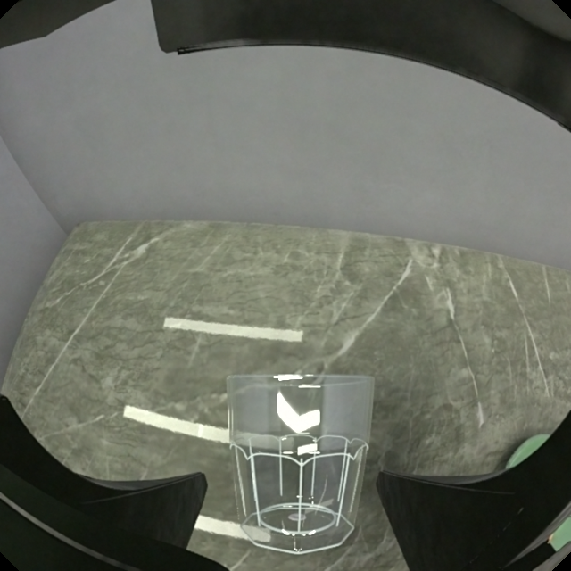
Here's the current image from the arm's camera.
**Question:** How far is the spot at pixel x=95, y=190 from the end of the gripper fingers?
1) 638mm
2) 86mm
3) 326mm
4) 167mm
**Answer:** 3

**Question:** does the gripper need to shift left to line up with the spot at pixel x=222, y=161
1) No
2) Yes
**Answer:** 2

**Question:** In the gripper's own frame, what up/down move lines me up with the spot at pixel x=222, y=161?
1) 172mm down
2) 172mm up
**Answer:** 2

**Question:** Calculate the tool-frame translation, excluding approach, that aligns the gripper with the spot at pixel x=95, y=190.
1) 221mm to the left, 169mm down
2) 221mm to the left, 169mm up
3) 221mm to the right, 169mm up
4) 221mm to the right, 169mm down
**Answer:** 2

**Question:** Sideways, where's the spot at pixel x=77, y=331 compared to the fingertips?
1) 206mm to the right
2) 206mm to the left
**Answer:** 2

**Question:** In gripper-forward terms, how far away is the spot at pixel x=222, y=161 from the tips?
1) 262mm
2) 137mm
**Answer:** 2

